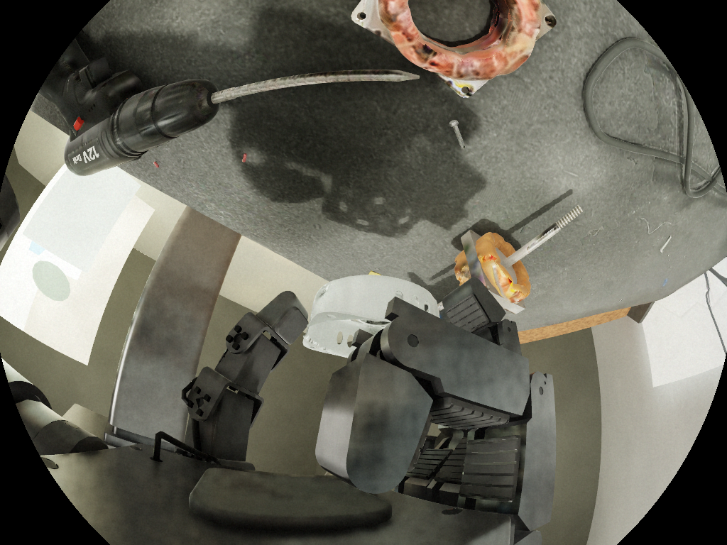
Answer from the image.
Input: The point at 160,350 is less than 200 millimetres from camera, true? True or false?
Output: false
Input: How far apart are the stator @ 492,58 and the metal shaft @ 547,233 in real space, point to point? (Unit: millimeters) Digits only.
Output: 151
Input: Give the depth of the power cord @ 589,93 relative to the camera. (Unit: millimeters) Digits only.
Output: 84
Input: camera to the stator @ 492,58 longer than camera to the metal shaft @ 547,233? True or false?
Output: false
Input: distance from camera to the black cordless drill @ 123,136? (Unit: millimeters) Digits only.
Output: 96
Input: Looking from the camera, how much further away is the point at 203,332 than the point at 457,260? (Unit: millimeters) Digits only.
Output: 159
